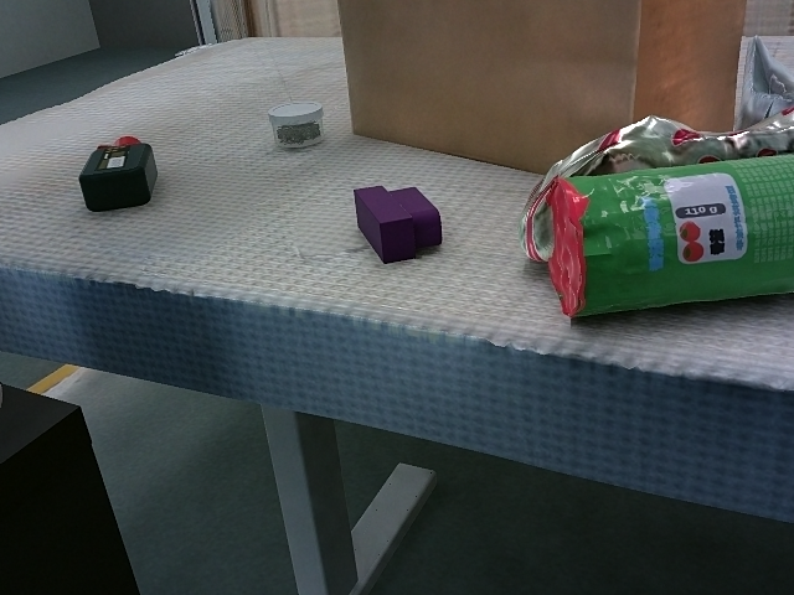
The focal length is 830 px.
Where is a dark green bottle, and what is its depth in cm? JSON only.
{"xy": [133, 172], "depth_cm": 60.2}
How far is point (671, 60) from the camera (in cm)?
54.5
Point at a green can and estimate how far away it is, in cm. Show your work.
Location: (747, 213)
Edge pixels: (666, 167), (680, 302)
Apparent size = sqrt((680 - 666)^2 + (302 - 167)^2) = 136 px
True size ≈ 6.5 cm
Depth = focal length * true size / apparent size = 830 * 6.5 / 136 = 39.7 cm
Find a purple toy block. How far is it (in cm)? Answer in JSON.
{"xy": [391, 223], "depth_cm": 47.8}
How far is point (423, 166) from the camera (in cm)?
64.0
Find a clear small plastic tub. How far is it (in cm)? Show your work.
Location: (294, 140)
Edge pixels: (274, 137), (323, 130)
Apparent size = sqrt((323 - 274)^2 + (137 - 130)^2) = 49 px
True size ≈ 4.3 cm
Depth = focal length * true size / apparent size = 830 * 4.3 / 49 = 72.8 cm
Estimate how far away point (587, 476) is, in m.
0.413
